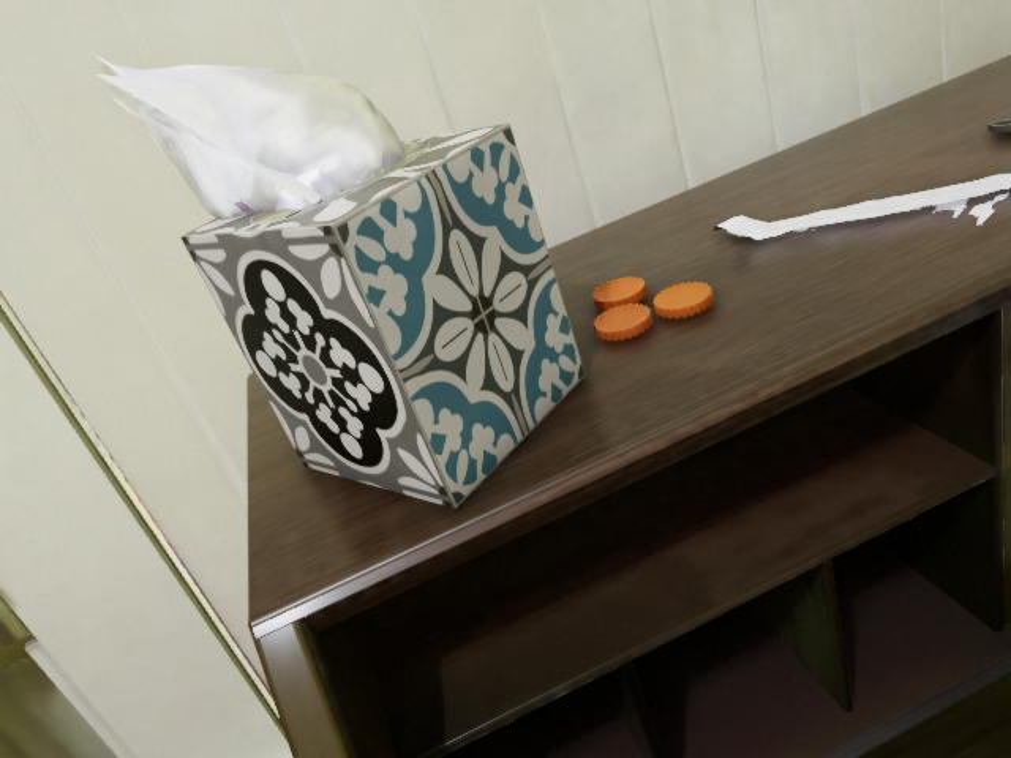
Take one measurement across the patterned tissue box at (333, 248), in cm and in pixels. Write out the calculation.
True span ≈ 15.0 cm
Edges: (219, 307), (519, 153)
Span in pixels = √((519 − 219)² + (307 − 153)²) = 337 px
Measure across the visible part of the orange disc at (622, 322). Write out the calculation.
True span ≈ 3.1 cm
Edges: (594, 330), (650, 315)
Span in pixels = √((650 − 594)² + (330 − 315)²) = 58 px
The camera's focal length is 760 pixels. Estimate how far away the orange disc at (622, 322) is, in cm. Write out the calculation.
Distance from the camera = focal length × true span ÷ span in pixels = 760 × 3.1 ÷ 58 = 40.6 cm
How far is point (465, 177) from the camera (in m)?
0.309
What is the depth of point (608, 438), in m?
0.334
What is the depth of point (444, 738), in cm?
37.1
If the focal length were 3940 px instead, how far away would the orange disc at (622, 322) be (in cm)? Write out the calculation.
Distance from the camera = focal length × true span ÷ span in pixels = 3940 × 3.1 ÷ 58 = 210.6 cm
